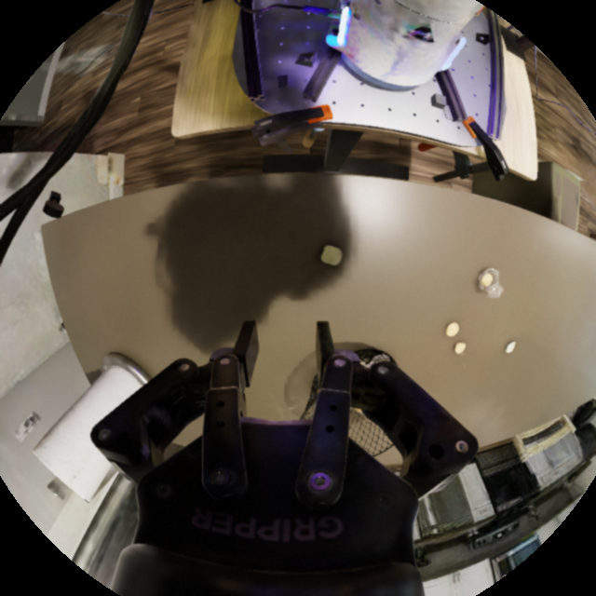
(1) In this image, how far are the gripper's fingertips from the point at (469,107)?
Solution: About 444 millimeters straight-line.
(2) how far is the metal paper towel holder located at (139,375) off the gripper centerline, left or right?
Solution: 325 millimeters to the left, roughly.
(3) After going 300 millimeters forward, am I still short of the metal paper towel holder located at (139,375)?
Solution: nope
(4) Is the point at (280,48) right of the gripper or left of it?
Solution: Easy: left.
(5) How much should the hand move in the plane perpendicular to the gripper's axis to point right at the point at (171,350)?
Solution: I'd say 229 millimeters to the left and 166 millimeters down.
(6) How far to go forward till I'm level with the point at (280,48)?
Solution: Looks like 225 millimeters.
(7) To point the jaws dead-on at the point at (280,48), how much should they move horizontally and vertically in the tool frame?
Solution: To line the gripper up with the point at (280,48) in its own frame, it should move 19 millimeters to the left and 343 millimeters up.
